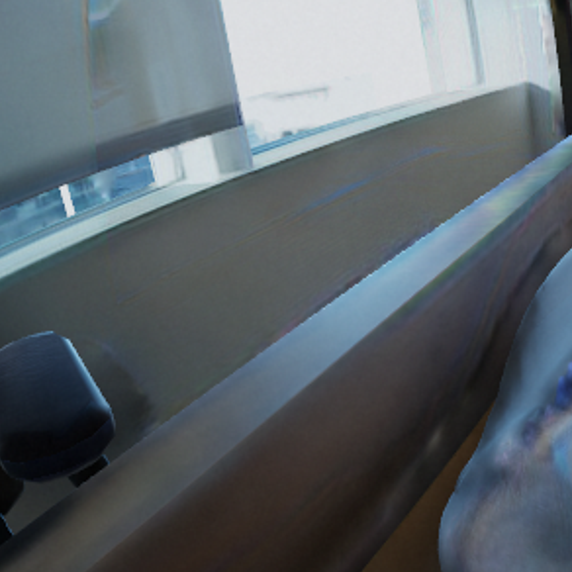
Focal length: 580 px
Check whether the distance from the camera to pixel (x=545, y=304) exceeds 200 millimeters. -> Yes.
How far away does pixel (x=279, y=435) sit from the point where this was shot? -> 177 millimeters.
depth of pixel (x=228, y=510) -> 162 millimeters.
